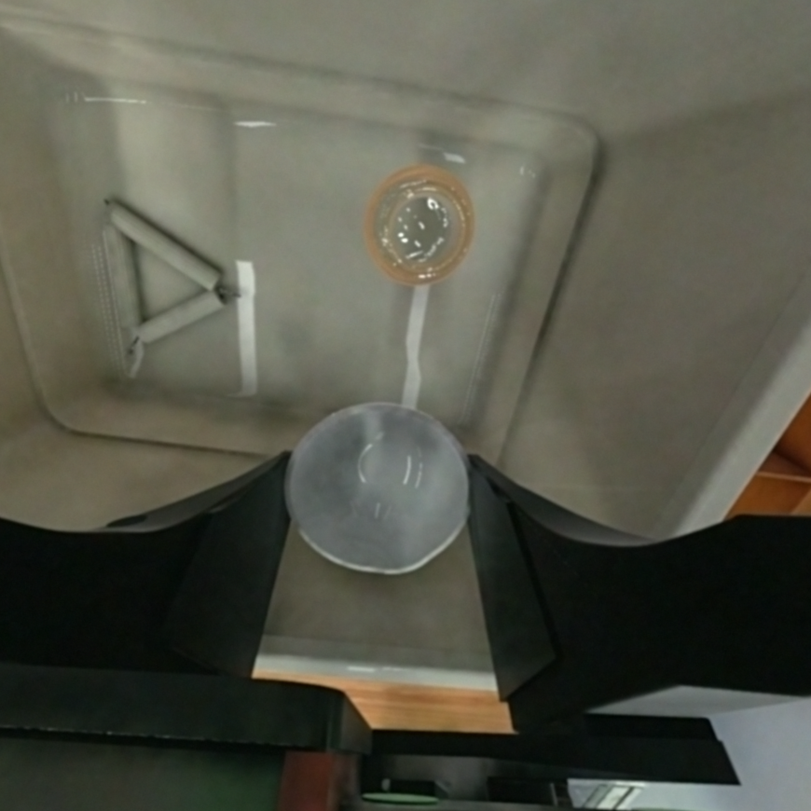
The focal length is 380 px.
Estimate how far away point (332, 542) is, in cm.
14.2
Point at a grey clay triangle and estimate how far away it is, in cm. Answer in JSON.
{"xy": [113, 214], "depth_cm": 19.2}
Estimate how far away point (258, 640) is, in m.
0.111
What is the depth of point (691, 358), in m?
0.107
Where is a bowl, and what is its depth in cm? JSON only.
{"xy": [371, 497], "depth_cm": 15.3}
